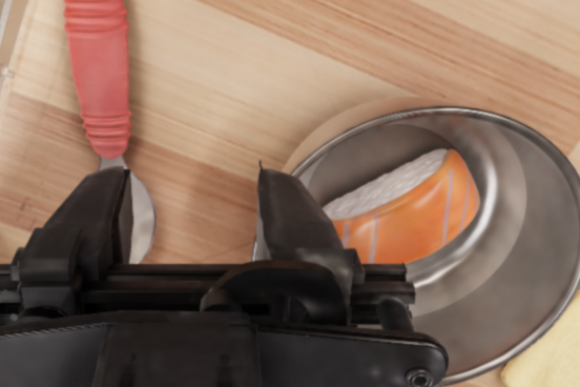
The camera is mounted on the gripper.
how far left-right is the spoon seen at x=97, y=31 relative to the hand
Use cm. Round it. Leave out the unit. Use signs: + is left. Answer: +4
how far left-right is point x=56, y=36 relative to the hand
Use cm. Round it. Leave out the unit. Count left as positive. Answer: +5
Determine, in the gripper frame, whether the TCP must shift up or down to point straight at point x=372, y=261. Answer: down
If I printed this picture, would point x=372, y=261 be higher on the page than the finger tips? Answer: no
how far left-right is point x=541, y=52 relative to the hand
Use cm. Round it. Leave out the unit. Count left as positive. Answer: -13
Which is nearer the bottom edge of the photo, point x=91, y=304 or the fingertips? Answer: point x=91, y=304
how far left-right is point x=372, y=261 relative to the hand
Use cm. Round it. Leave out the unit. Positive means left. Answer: -7
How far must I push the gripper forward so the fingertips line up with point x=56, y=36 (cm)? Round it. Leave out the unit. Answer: 7
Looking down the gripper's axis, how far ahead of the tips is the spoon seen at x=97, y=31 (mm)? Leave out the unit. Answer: 56
